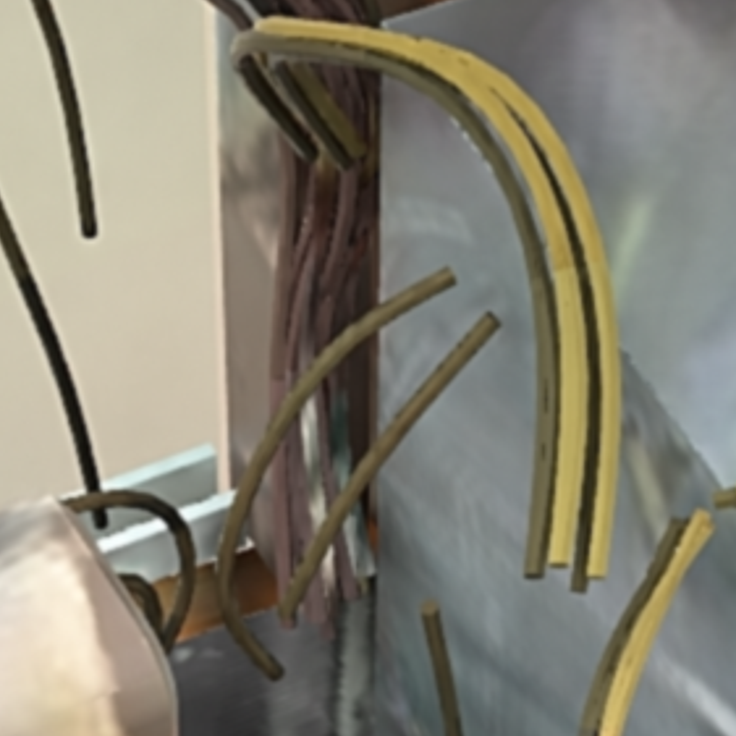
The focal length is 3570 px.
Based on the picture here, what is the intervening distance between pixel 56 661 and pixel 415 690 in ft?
0.419

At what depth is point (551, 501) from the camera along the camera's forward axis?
385mm

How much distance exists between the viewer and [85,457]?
53.6 centimetres

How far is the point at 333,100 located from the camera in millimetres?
450

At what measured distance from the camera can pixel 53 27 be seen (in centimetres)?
48.6

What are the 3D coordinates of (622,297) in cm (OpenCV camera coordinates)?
(2.9, -0.8, 41.1)

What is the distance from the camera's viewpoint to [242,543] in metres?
0.583

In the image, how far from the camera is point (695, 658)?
415mm

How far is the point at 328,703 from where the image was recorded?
0.560m

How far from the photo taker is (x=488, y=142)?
390mm

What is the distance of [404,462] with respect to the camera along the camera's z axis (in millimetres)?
491

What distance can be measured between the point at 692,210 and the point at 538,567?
5.8 centimetres

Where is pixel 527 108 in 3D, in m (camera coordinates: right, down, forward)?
(0.017, -0.028, 0.388)

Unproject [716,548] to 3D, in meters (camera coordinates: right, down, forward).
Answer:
(0.039, 0.020, 0.398)
